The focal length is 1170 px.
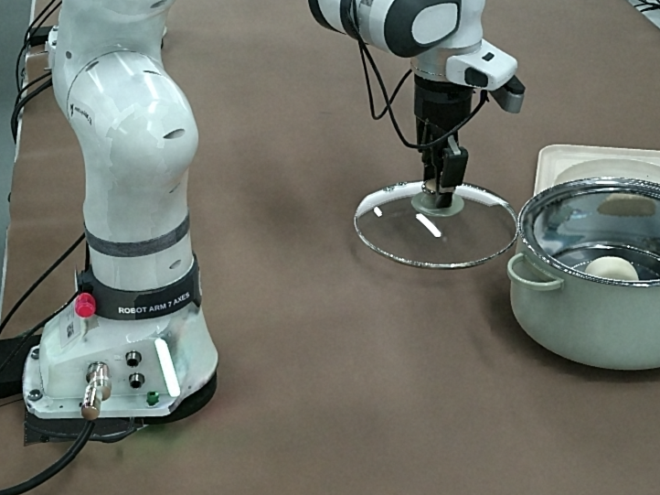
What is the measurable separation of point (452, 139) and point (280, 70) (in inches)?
27.80

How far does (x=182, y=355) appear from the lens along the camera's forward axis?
4.222 ft

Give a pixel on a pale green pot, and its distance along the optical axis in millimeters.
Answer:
(643, 327), 1299 millimeters

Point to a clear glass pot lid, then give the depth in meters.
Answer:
[397, 206], 1.589 meters

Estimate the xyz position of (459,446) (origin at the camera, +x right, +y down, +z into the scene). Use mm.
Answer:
(140, 215, 1265)

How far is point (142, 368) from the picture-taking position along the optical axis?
4.190 ft

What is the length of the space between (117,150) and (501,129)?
955mm

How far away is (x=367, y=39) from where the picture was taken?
1380mm

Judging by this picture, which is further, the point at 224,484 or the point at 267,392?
the point at 267,392

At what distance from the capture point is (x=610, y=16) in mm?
2296

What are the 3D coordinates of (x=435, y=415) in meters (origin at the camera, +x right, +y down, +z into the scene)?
(0.118, 0.189, 1.308)

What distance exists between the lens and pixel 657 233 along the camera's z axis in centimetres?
146.5

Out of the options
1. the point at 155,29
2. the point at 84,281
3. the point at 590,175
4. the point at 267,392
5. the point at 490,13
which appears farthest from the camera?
the point at 490,13

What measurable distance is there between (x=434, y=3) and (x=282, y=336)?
0.442 meters

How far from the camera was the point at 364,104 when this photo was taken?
6.548 ft

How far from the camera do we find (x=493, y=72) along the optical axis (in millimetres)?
1418

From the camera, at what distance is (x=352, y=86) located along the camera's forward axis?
206.1 cm

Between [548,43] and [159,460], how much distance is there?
4.147ft

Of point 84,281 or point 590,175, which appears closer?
point 84,281
